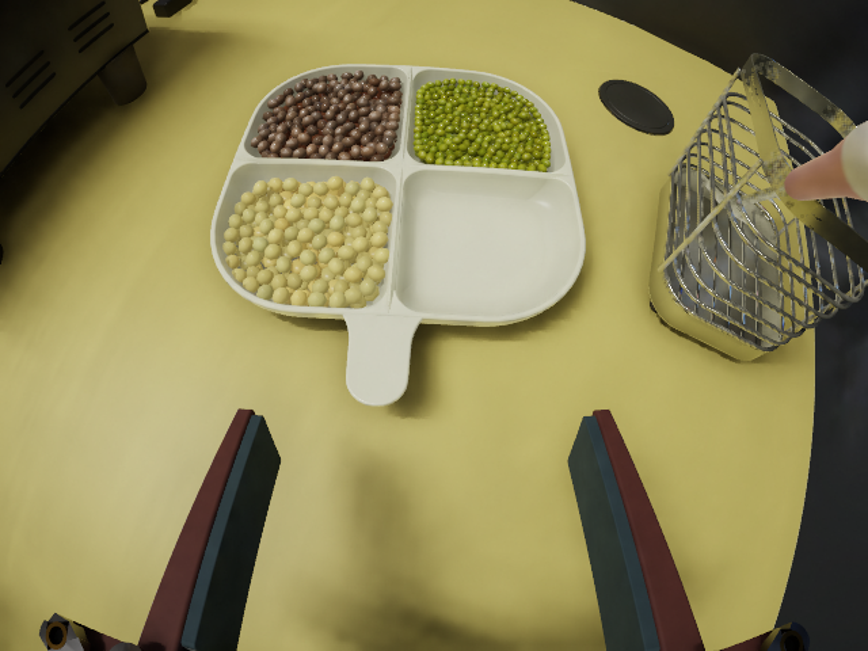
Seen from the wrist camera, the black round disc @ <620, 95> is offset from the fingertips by 13.3 cm right.
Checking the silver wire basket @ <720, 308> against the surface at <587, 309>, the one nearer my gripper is the surface at <587, 309>.
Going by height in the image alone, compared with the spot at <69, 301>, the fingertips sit lower.
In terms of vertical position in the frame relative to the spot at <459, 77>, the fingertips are further down.
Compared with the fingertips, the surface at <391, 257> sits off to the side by 1.4 cm left.
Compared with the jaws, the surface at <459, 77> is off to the right.
